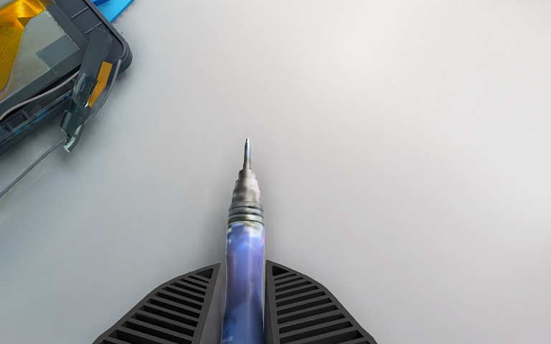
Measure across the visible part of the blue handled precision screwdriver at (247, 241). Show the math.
Real size ≈ 1.1 cm
Endpoints: (226, 241), (264, 241)
Size in pixels = 264 - 226 = 38 px
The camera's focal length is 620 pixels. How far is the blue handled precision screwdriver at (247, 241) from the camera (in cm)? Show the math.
Depth = focal length · real size / size in pixels = 620 · 1.1 / 38 = 17.9 cm
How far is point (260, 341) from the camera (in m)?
0.167
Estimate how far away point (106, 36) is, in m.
0.203
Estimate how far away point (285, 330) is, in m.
0.139
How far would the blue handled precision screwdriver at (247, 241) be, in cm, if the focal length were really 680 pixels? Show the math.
Depth = focal length · real size / size in pixels = 680 · 1.1 / 38 = 19.7 cm
